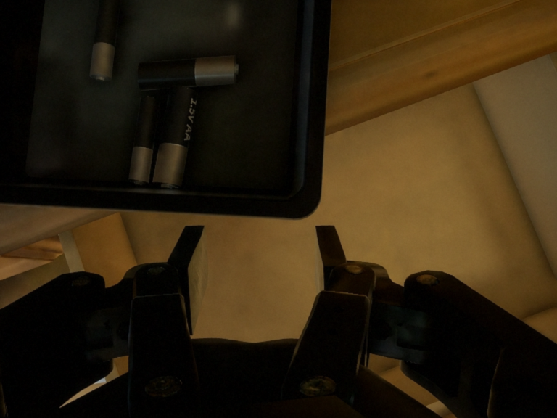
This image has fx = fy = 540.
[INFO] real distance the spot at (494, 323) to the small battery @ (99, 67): 23 centimeters.
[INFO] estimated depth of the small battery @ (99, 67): 27 centimeters.
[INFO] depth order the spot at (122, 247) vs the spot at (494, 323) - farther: The spot at (122, 247).
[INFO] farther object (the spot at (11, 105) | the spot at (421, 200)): The spot at (421, 200).
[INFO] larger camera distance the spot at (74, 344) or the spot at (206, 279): The spot at (206, 279).
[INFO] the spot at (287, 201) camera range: 23 centimeters.
